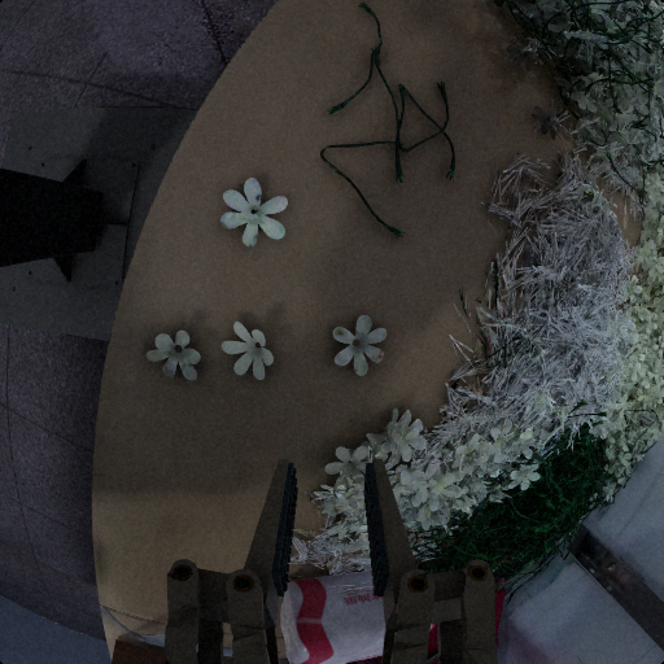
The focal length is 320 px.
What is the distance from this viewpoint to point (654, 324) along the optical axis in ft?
0.865

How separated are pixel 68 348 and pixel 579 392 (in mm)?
1225

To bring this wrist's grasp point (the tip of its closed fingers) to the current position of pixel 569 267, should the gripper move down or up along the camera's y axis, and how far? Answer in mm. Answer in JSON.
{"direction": "up", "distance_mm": 111}

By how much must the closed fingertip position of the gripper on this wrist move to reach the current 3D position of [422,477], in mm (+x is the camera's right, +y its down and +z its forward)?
(64, 39, 75)

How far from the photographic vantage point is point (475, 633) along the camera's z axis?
0.161 feet

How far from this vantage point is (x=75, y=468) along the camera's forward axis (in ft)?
2.992

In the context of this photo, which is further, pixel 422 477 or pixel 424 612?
pixel 422 477

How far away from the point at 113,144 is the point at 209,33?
57.3 centimetres

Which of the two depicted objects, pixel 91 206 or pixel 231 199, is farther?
pixel 91 206

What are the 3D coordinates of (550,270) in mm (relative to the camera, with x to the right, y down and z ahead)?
(152, -43, 185)

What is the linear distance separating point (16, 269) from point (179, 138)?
0.474m

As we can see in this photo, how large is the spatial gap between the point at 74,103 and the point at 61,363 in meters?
0.853

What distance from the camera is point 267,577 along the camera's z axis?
0.074m

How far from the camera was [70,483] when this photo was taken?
0.920 meters

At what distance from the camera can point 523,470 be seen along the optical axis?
0.772 feet

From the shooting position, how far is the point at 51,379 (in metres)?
0.808

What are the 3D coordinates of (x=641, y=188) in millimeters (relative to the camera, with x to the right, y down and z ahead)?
(355, -164, 220)

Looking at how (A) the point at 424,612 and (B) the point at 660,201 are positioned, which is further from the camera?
(B) the point at 660,201

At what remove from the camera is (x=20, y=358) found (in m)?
0.754

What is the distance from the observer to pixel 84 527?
38.93 inches

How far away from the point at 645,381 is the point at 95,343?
1276mm

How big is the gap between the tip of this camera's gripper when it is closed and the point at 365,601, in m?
0.207

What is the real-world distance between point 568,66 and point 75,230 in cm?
69.0

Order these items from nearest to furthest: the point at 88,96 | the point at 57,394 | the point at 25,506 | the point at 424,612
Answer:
the point at 424,612 < the point at 88,96 < the point at 57,394 < the point at 25,506

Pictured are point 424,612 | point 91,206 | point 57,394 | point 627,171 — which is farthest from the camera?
point 57,394

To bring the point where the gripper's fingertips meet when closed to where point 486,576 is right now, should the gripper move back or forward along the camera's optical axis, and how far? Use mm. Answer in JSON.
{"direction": "back", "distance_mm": 64}

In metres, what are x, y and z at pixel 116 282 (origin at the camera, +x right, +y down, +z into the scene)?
(-0.433, -0.100, 0.541)
